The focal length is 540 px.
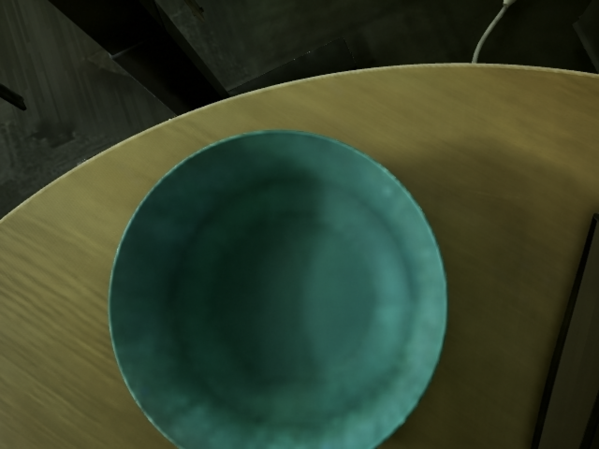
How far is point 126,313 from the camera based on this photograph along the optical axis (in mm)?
287

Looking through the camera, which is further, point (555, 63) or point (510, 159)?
point (555, 63)

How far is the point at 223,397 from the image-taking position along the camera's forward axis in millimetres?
311

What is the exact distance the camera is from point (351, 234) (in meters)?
0.319

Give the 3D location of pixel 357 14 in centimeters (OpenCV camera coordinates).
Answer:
(12.0, -43.8, 113.2)

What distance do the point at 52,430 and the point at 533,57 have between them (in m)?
1.045

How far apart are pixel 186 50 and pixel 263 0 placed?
1.471ft

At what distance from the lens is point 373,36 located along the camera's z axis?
1.119m

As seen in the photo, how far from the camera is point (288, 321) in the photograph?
32.1 centimetres

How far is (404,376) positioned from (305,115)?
0.557 feet

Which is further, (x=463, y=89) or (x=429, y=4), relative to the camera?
(x=429, y=4)

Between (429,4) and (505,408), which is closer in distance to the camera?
(505,408)

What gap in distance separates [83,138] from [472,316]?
1088 mm

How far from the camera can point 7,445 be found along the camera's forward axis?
35.0 cm

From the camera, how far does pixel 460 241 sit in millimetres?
319

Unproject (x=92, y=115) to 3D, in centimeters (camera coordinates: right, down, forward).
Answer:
(-46.1, -24.2, 120.6)

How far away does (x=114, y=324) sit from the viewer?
0.277 meters
